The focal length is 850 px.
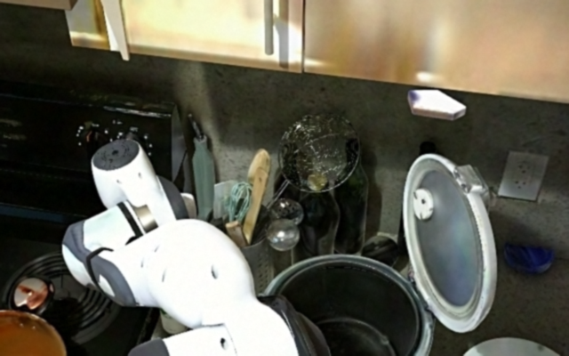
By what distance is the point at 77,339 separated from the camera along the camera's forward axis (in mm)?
1510

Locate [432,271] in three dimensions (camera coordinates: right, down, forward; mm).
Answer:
(231, 145, 1331)

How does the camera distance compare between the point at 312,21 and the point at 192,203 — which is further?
the point at 192,203

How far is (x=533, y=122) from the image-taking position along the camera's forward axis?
1.468 metres

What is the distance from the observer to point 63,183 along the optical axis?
1.683 metres

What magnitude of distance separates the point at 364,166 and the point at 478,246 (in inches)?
19.40

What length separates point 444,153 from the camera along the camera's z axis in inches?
61.29

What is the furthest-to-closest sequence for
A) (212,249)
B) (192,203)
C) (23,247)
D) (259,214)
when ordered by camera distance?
(23,247), (259,214), (192,203), (212,249)

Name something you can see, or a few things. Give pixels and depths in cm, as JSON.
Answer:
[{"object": "teal whisk", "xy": [241, 217], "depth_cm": 152.3}, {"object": "wooden spoon", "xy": [256, 189], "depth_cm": 147.2}, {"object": "cooker", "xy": [436, 250], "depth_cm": 130.8}, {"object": "steel ladle", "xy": [279, 235], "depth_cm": 145.7}]

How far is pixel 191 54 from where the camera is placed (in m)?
1.175

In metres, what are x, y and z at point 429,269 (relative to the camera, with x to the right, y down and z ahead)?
(0.229, 0.143, 1.339)

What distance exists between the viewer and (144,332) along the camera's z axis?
1.547 metres

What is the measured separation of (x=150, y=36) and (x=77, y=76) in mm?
478

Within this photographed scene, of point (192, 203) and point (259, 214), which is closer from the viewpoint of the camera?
point (192, 203)

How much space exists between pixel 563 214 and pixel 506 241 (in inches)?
5.19

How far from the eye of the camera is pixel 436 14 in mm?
1055

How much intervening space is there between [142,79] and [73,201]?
0.313 meters

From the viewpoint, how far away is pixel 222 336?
85.1 centimetres
